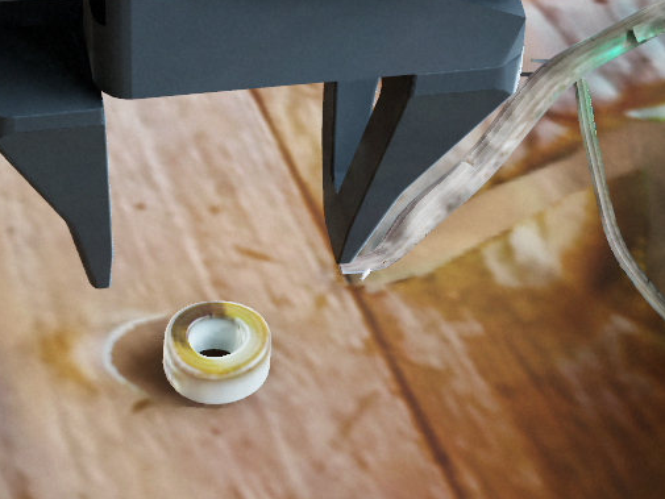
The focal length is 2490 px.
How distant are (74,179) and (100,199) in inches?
0.42

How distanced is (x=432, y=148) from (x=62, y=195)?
65 millimetres

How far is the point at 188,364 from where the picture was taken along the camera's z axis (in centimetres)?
49.1

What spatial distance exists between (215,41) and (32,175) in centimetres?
4.3

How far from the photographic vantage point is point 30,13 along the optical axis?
41.1cm

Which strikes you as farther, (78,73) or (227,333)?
(227,333)

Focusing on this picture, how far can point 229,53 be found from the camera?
399 mm

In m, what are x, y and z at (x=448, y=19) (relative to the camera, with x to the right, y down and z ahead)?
(0.019, -0.037, 0.404)

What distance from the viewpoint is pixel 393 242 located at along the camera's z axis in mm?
523

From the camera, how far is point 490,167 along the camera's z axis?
53.3cm

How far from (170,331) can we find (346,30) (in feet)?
0.371

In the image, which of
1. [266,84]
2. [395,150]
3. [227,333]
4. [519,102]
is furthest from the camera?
[519,102]

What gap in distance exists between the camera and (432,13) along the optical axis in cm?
40.3

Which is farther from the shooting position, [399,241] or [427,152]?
[399,241]

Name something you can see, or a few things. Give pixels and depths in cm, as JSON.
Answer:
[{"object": "small bushing", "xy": [216, 319], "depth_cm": 50.0}]

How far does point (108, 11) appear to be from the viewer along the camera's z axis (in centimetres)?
38.7

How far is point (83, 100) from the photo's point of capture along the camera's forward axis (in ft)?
1.316

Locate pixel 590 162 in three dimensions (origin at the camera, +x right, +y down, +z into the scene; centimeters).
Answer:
(5.5, -1.8, 52.5)
